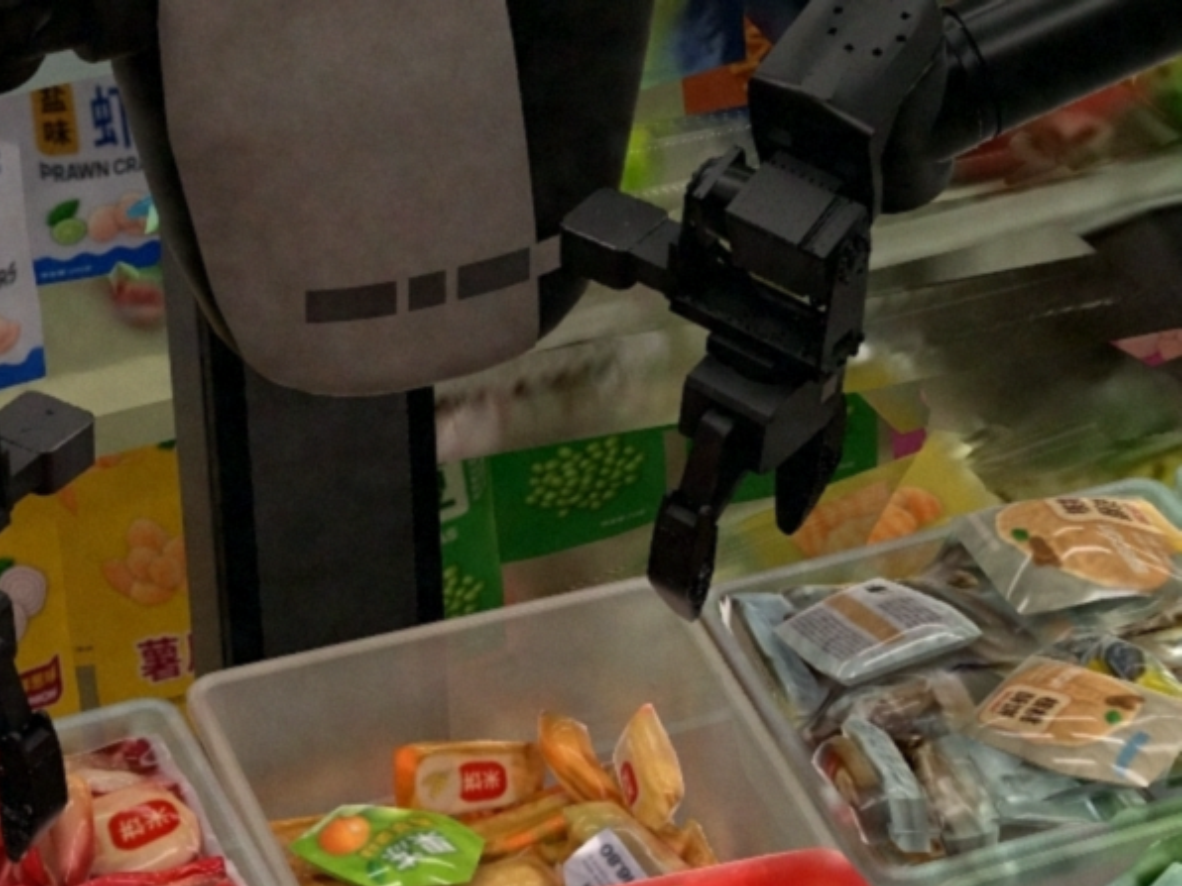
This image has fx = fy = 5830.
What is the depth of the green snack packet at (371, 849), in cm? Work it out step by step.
True span ≈ 10.7 cm
Edges: (297, 840), (477, 862)
Span in pixels = √((477 - 297)² + (862 - 840)²) = 181 px
Depth = focal length · true span / span in pixels = 5830 · 10.7 / 181 = 344.6 cm
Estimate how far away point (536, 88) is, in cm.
321.2
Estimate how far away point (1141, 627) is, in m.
3.331
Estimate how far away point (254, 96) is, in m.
3.164
